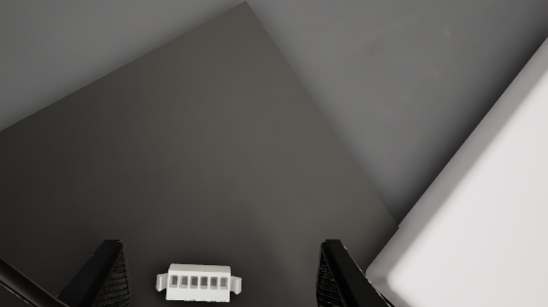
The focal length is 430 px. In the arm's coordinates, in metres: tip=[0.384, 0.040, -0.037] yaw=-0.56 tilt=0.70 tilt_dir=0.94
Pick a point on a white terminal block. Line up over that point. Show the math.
White terminal block: pixel (181, 283)
Where the gripper would land: (220, 259)
Gap right in the picture ≈ -0.015 m
Gap up in the picture ≈ -0.008 m
Picture right, in the arm's axes = (cos(yaw), sin(yaw)) = (cos(-0.56), sin(-0.56)) = (0.847, -0.531)
Picture up, in the arm's axes = (-sin(yaw), cos(yaw)) = (0.531, 0.847)
Move = gap right · picture right + gap up · picture up = -0.015 · (0.847, -0.531) + (-0.008) · (0.531, 0.847) = (-0.017, 0.001) m
Goal = tip + move = (0.384, 0.040) + (-0.017, 0.001) = (0.367, 0.041) m
Length of the move = √((-0.017)² + 0.001²) = 0.017 m
Lined up already (within 0.02 m)? 0.017 < 0.02, so yes
